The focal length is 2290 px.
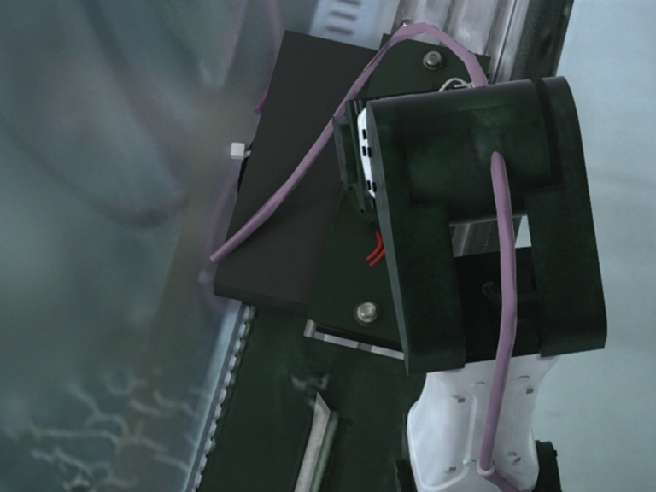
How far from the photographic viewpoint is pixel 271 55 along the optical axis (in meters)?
1.481

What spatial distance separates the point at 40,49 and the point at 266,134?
16.6cm

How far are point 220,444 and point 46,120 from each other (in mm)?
246

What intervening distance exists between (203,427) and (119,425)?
0.051 m

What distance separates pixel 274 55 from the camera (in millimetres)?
1481

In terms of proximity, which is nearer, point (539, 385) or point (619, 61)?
point (539, 385)

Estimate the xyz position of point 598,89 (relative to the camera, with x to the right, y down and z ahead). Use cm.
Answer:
(17.5, -10.1, 147.8)

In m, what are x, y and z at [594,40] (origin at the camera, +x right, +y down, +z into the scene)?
(0.174, -0.134, 1.492)

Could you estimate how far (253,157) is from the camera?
4.689ft

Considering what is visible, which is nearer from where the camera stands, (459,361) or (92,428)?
(459,361)

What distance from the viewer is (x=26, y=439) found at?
4.534ft

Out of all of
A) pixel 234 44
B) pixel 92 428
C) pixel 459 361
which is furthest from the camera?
pixel 234 44

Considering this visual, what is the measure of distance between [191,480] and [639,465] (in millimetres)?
270

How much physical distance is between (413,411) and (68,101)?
1.286 feet

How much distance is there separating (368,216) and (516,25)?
0.184m

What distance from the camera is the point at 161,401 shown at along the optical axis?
4.562ft

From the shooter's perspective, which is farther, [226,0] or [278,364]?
[226,0]

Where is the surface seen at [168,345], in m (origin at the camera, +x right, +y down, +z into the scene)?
(-0.098, 0.061, 1.404)

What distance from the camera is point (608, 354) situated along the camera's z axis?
4.625 feet

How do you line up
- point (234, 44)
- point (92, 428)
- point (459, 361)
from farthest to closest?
1. point (234, 44)
2. point (92, 428)
3. point (459, 361)

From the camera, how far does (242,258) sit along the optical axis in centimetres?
140.4

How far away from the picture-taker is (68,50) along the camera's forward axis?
1484mm

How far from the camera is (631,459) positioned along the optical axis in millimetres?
1384
